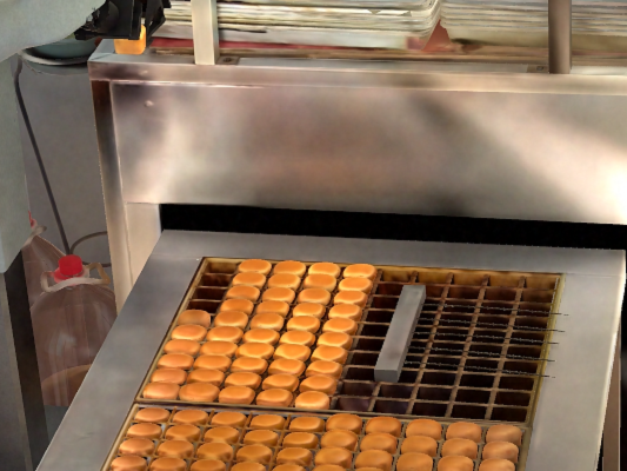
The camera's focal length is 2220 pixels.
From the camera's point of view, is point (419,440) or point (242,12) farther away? point (242,12)
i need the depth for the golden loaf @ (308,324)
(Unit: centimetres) 392
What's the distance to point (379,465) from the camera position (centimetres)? 353
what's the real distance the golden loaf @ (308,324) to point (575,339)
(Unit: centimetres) 47
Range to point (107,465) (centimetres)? 359
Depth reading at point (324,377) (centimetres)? 377
